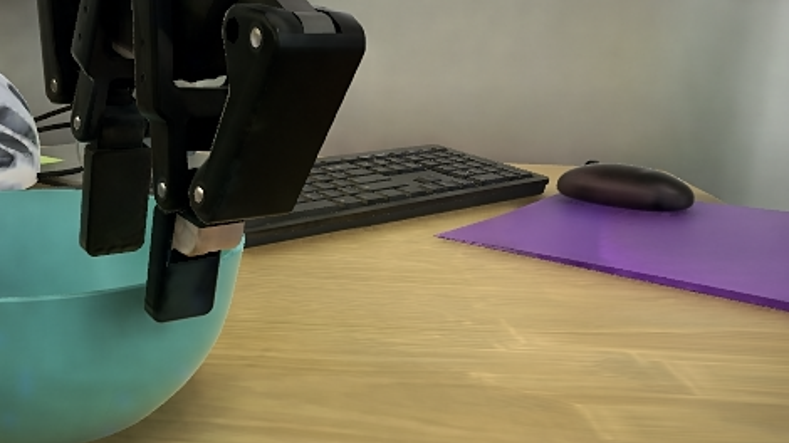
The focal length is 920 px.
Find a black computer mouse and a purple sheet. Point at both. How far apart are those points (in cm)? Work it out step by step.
Black computer mouse: pixel (596, 183), depth ≈ 73.8 cm
Purple sheet: pixel (783, 265), depth ≈ 57.4 cm
Gap across the image ≈ 9.5 cm
Depth gap = 73.8 − 57.4 = 16.4 cm
Distance = √(gap across the image² + depth gap²) = √(9.5² + 16.4²) = 19.0 cm
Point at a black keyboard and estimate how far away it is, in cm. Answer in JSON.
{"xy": [331, 192], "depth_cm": 69.3}
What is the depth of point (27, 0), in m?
0.97
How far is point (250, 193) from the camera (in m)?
0.23
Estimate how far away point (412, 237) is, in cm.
65.5
